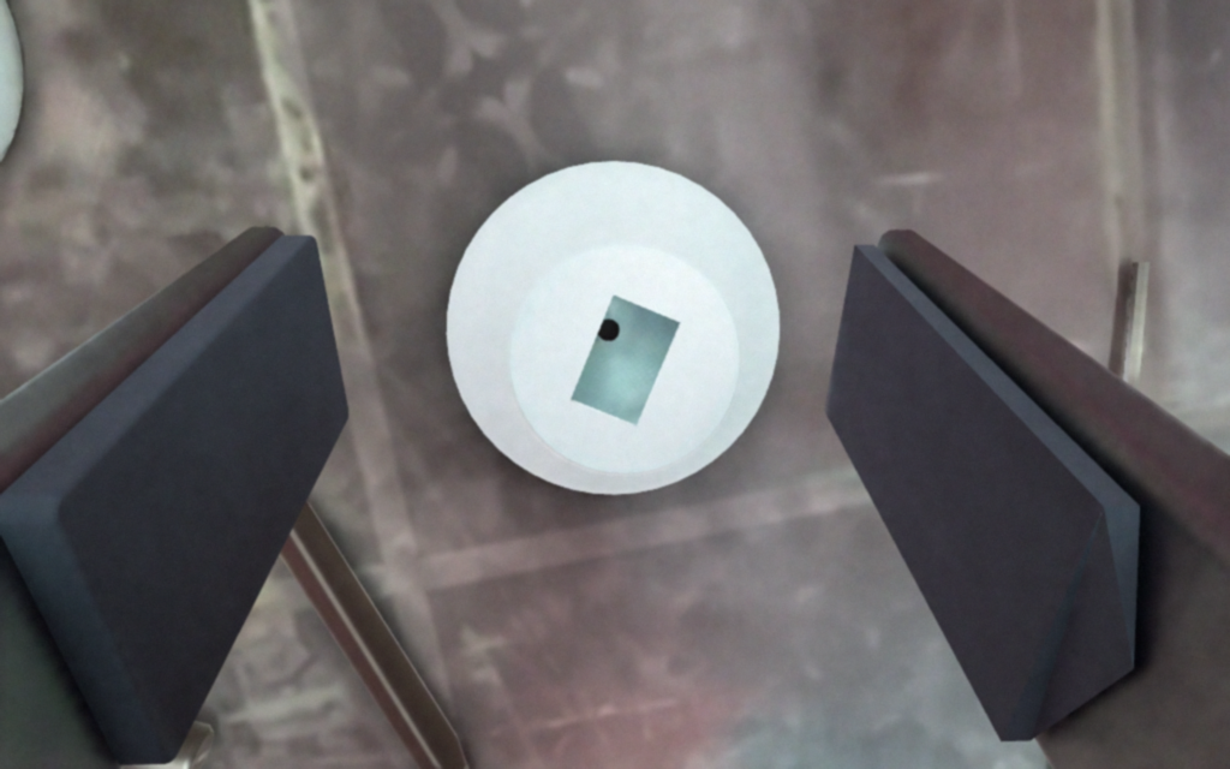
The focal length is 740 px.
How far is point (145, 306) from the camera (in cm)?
5.6
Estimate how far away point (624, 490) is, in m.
0.13
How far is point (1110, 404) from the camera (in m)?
0.05
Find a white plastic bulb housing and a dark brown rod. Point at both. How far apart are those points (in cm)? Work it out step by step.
White plastic bulb housing: pixel (520, 398), depth ≈ 9.1 cm
Dark brown rod: pixel (347, 615), depth ≈ 13.5 cm
Gap across the image ≈ 5.5 cm
Depth gap = 13.5 - 9.1 = 4.4 cm
Distance = √(gap across the image² + depth gap²) = √(5.5² + 4.4²) = 7.0 cm
